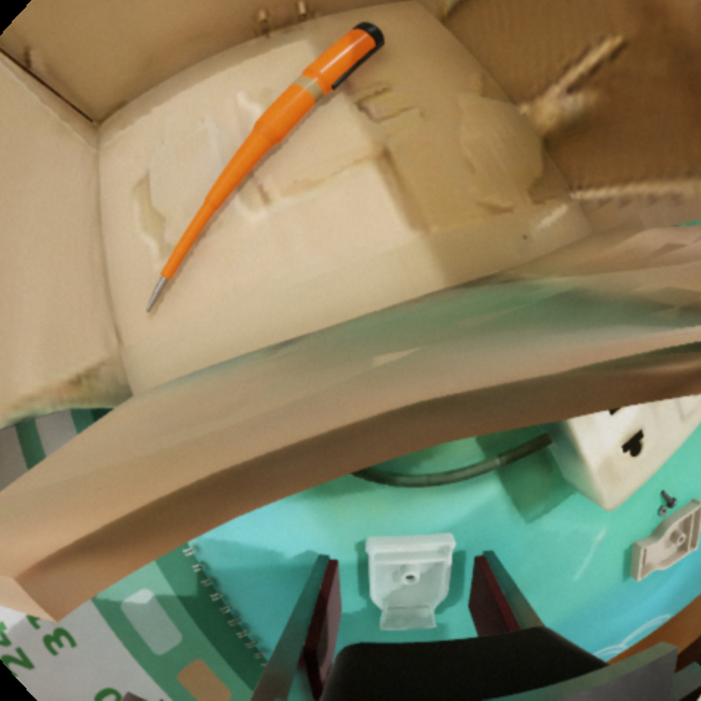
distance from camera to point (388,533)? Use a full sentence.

Point (388,533) has a depth from the camera of 4.1 inches.

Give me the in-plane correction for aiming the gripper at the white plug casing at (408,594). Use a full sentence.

For a straight-on approach to the white plug casing at (408,594), shift the end effector 0.1 inches to the right and 0.4 inches down.

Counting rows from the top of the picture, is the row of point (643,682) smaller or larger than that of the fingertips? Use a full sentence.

The row number is larger for point (643,682).

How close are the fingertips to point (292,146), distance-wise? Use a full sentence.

From the fingertips, the distance to point (292,146) comes to 6.1 inches.

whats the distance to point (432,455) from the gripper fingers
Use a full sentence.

Right now, point (432,455) is 1.8 inches from the gripper tips.

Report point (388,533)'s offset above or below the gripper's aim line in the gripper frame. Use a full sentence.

Measured in the wrist cam image, point (388,533)'s vertical distance from the end effector's aim line is 0.6 inches up.

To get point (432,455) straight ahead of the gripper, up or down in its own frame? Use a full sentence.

To aim directly at point (432,455), the end effector must shift, in its own frame, up.

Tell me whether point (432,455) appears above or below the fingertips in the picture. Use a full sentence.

In the picture, point (432,455) is above the fingertips.

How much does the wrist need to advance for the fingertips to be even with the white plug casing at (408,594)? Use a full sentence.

The fingertips would draw level with the white plug casing at (408,594) after a forward move of 0.4 inches.

